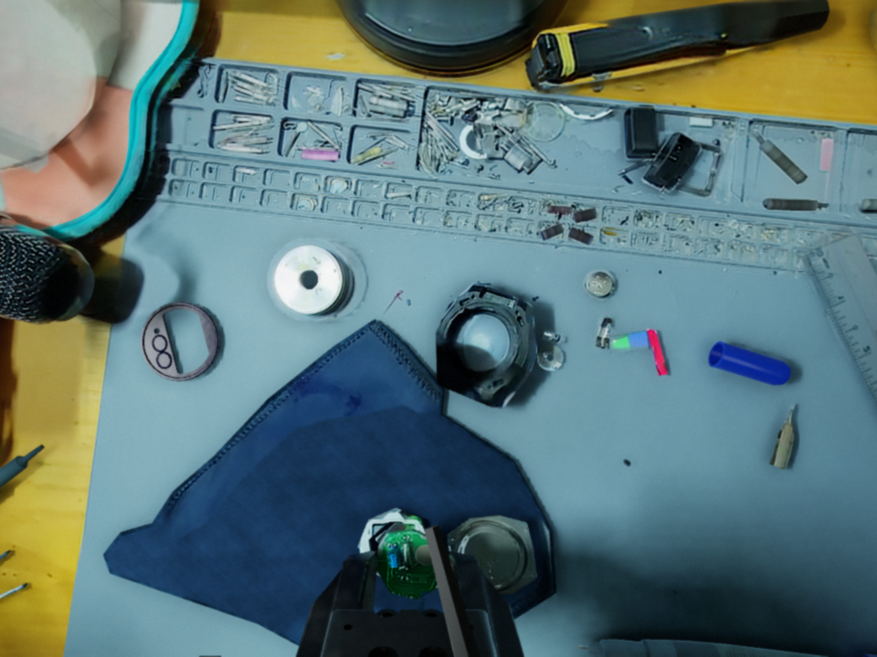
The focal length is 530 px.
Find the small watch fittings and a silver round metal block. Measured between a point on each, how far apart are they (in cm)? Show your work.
Small watch fittings: at (472, 113), depth ~ 22.5 cm
Silver round metal block: at (316, 259), depth ~ 22.3 cm
Gap in the image plane ~ 9.0 cm
Depth gap = 22.5 - 22.3 = 0.2 cm
Total distance = sqrt(gap in the image plane**2 + depth gap**2) = sqrt(9.0**2 + 0.2**2) = 9.0 cm
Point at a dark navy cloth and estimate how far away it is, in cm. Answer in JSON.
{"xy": [355, 452], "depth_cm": 22.5}
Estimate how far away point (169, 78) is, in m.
0.232
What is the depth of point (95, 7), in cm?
21.0
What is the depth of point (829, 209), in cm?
22.2
